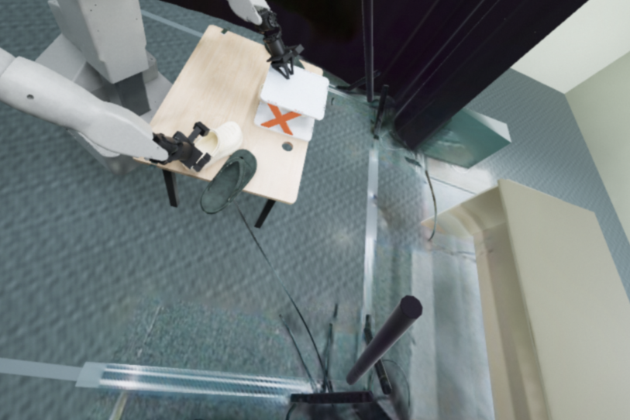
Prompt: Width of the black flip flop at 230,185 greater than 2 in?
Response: yes

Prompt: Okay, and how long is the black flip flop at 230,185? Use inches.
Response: 11.3

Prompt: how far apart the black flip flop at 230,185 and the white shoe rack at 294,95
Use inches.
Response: 17.0

